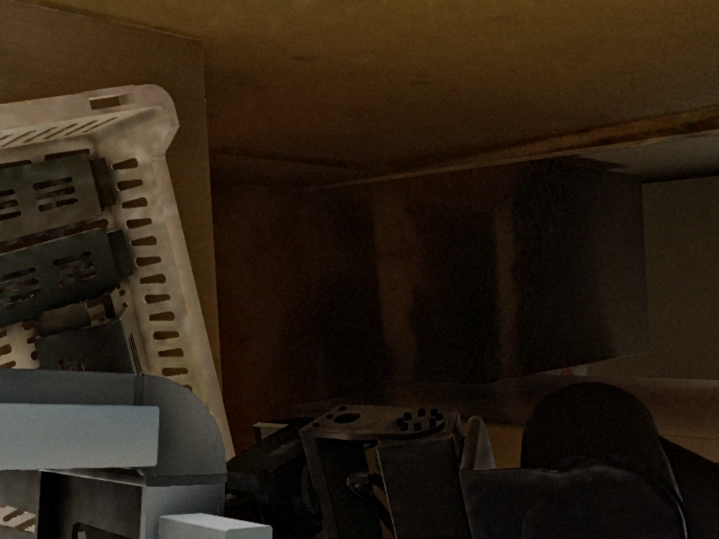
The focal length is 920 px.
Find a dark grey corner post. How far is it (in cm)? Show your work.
Pixel: (80, 337)
Edge pixels: (36, 353), (133, 329)
Span in the image = √((133 − 36)² + (353 − 329)²) = 100 px
Real span ≈ 8.3 cm
Depth = focal length × real span / span in the image = 920 × 8.3 / 100 = 76.4 cm
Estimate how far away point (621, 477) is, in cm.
41.4
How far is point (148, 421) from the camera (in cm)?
11.7
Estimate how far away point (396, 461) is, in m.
0.493
